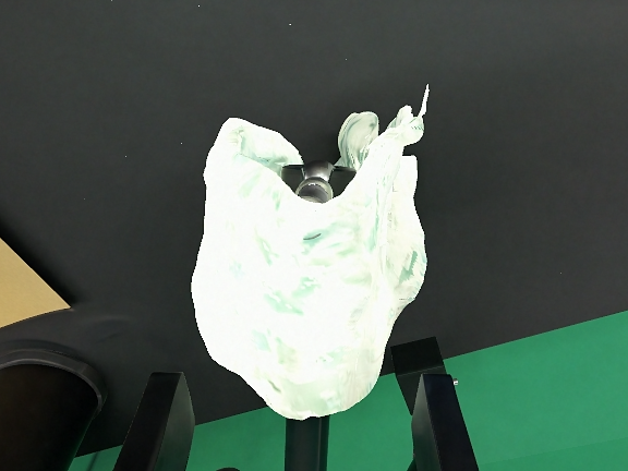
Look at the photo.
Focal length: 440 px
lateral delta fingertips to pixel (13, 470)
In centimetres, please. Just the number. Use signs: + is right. -23.8
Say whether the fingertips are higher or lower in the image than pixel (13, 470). higher
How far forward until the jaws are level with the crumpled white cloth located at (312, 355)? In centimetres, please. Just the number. 4.4
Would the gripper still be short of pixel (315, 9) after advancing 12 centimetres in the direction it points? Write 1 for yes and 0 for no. 1
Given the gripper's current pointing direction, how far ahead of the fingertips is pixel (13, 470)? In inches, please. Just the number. 4.6
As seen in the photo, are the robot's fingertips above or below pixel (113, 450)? above
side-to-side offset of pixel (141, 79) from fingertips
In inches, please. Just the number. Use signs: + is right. -4.4
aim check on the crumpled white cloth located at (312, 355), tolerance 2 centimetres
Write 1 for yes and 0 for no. 0
